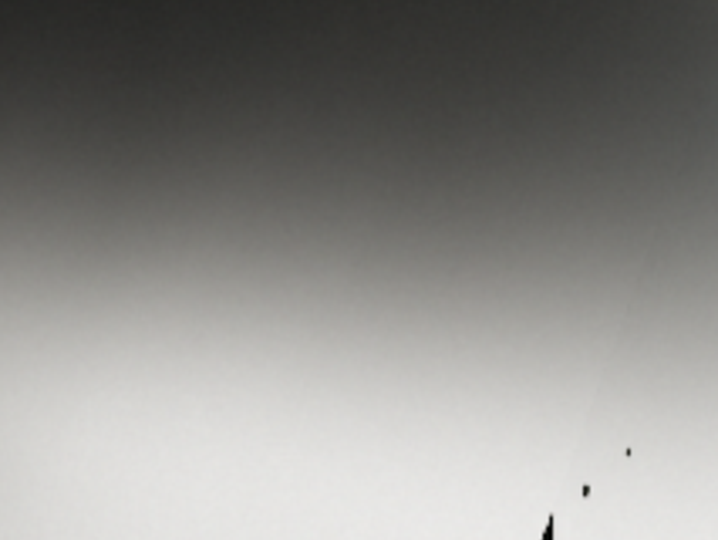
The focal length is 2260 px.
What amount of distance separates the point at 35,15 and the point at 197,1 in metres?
0.032

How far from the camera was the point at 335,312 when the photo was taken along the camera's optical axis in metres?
0.258

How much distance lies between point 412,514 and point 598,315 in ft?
0.362

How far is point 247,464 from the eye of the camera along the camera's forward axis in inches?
9.38

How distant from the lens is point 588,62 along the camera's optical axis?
14.34 inches

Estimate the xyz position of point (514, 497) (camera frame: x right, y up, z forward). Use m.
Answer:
(0.025, -0.037, 0.366)

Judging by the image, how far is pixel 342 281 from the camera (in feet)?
0.849

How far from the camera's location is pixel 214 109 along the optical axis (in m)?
0.212

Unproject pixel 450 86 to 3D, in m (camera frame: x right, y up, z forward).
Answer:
(0.012, 0.023, 0.288)

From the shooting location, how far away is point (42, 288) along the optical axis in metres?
0.183

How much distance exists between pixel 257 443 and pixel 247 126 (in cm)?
3.7

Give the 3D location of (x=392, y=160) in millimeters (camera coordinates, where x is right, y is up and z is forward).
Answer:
(4, 13, 270)

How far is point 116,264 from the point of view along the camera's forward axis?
0.645ft

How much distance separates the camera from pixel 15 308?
0.588 feet

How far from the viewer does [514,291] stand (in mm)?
341
